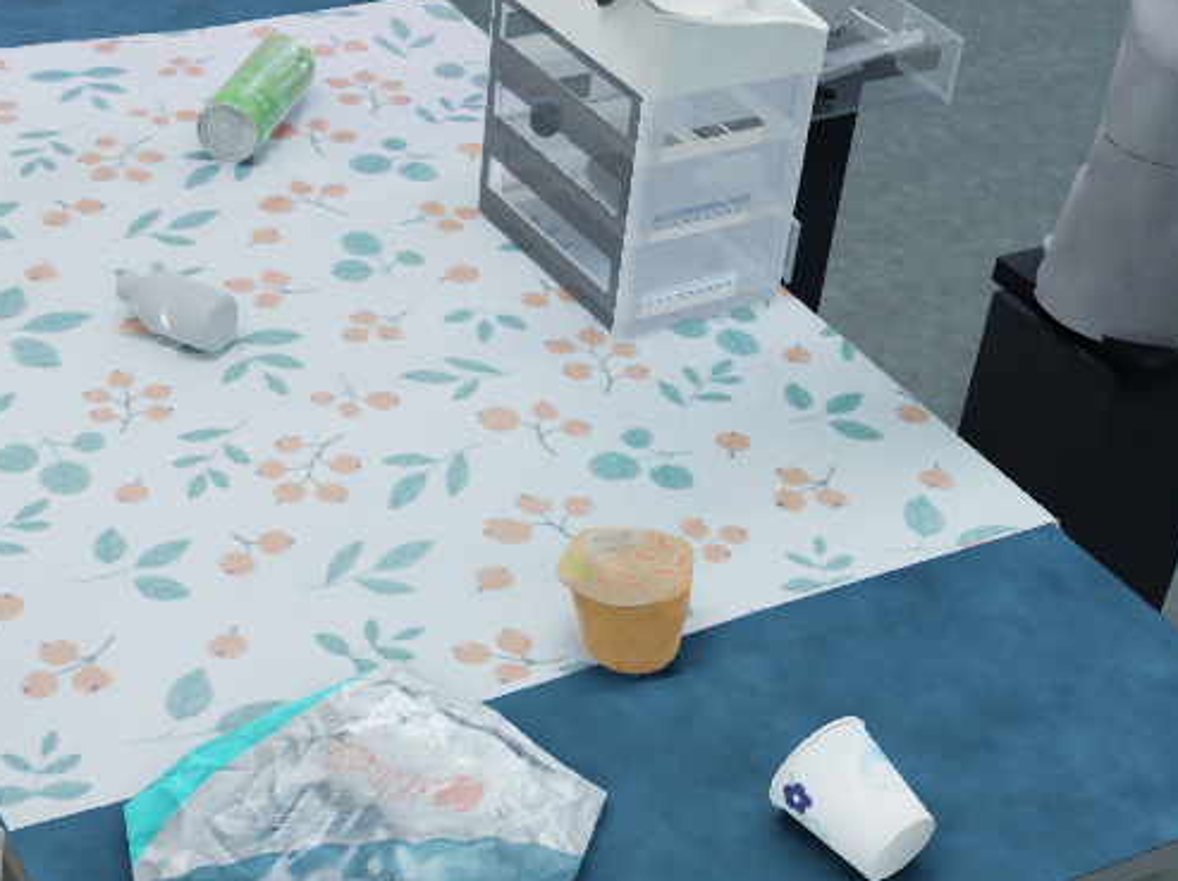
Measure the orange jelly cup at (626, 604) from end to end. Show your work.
Actual size ≈ 9.0 cm
Opposite edges: (626, 528), (626, 672)
Apparent size = 672 − 528 = 144 px
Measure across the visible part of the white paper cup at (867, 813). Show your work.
Actual size ≈ 8.9 cm
Opposite edges: (800, 746), (912, 858)
Apparent size = √((912 − 800)² + (858 − 746)²) = 158 px
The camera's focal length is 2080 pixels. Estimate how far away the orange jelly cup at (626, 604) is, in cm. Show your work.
Depth = focal length × actual size ÷ apparent size = 2080 × 9.0 ÷ 144 = 130.0 cm
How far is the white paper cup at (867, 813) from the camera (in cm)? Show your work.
Depth = focal length × actual size ÷ apparent size = 2080 × 8.9 ÷ 158 = 117.2 cm
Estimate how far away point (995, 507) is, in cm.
139.6
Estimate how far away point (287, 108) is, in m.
1.748
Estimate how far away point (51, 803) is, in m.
1.128
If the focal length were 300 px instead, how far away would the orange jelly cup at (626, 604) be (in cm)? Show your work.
Depth = focal length × actual size ÷ apparent size = 300 × 9.0 ÷ 144 = 18.8 cm
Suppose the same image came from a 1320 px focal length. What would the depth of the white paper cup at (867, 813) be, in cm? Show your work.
Depth = focal length × actual size ÷ apparent size = 1320 × 8.9 ÷ 158 = 74.4 cm
